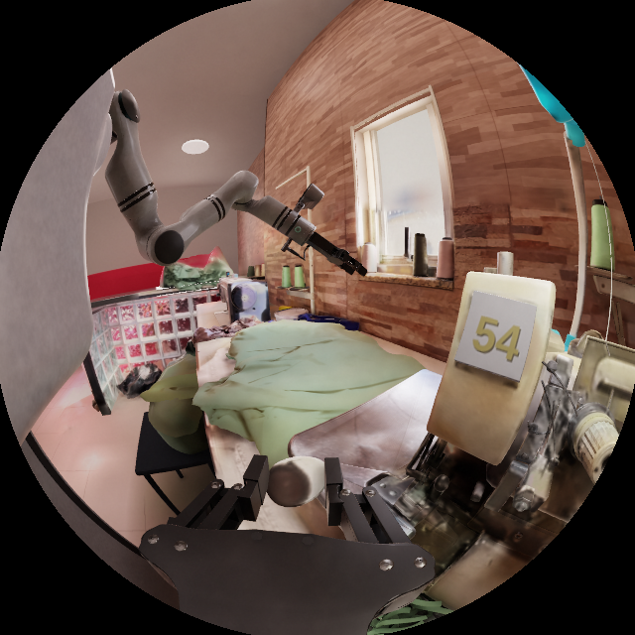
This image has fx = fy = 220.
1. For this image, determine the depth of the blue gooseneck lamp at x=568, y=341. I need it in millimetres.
104
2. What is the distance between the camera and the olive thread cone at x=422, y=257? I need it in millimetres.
552
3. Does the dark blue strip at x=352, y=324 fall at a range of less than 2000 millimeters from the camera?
Yes
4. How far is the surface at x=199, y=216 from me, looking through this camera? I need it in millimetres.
337
